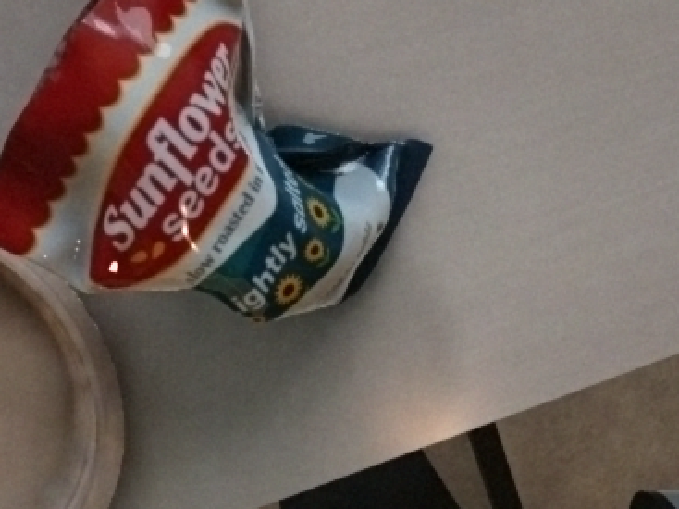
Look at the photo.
Q1. Tell me which of point (30, 448) and point (605, 339) is more distant from the lens.
A: point (605, 339)
B: point (30, 448)
A1. A

Q2. What's the depth to point (261, 428)?
A: 73.6 cm
B: 34.4 cm
C: 50.3 cm
A2. B

Q3. depth from camera for point (204, 459)
A: 34.1 cm
B: 19.7 cm
A3. A

